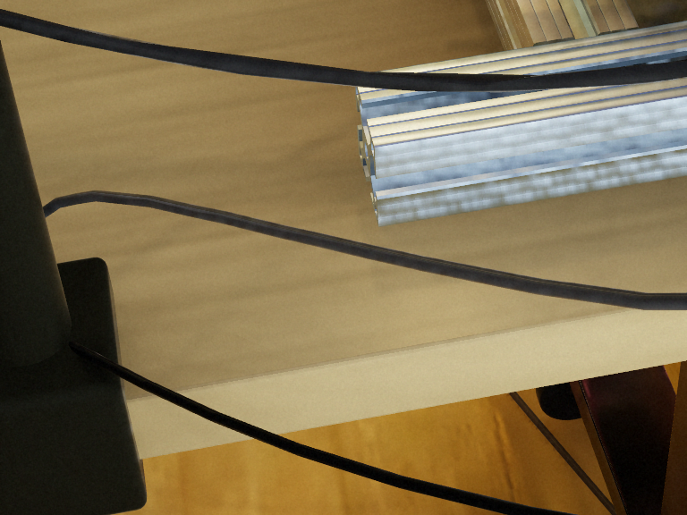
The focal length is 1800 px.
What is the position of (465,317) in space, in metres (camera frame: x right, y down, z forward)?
(0.040, 0.020, 0.585)

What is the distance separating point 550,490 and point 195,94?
90.1 centimetres

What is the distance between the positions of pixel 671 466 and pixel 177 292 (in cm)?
70.8

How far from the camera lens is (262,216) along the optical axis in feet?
2.045

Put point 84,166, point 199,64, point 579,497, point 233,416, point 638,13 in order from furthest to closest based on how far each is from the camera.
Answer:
point 579,497 > point 638,13 > point 84,166 > point 233,416 > point 199,64

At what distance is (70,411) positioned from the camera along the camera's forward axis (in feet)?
1.821

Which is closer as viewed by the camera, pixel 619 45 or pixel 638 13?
pixel 619 45

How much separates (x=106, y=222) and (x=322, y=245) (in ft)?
0.712

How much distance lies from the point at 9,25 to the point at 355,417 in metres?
0.171

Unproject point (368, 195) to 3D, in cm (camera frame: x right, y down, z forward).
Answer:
(0.9, -2.2, 62.8)

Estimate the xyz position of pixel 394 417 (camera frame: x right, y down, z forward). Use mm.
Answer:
(45, 139, 1571)

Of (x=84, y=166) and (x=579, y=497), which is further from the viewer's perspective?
(x=579, y=497)

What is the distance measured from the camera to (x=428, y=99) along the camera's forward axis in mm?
617

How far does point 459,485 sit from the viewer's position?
1.513 m

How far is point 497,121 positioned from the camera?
0.595 metres

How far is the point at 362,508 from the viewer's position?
59.18 inches

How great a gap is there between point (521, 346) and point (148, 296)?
125 mm

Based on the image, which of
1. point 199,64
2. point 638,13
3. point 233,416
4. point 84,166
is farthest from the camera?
point 638,13

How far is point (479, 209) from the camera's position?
0.619m

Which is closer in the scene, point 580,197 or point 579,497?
point 580,197

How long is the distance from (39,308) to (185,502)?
993 mm

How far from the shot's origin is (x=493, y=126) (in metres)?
0.594

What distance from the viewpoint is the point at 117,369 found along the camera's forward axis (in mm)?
542
